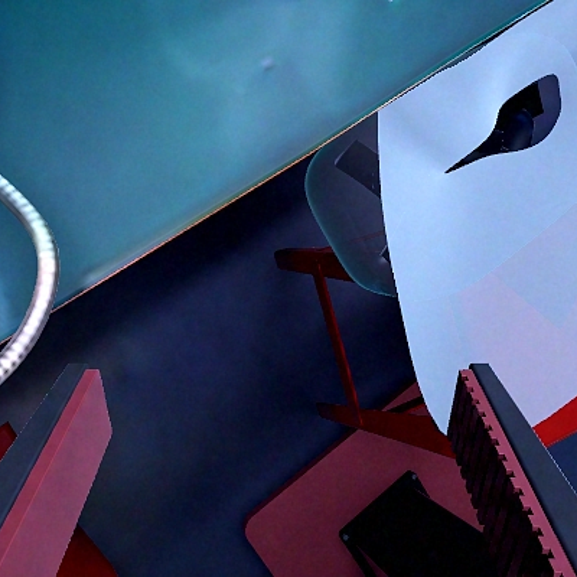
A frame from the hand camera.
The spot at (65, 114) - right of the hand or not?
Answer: no
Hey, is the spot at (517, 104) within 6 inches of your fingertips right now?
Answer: no
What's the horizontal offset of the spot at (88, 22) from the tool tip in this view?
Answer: left 2.7 inches
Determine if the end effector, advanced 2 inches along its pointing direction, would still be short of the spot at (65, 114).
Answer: yes
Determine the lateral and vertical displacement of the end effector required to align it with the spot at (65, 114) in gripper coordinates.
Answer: left 3.0 inches and up 2.1 inches
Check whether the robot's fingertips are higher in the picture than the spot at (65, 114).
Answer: no
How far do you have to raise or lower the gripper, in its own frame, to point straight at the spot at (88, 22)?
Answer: up 3.2 inches
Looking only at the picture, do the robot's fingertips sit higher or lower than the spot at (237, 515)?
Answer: higher
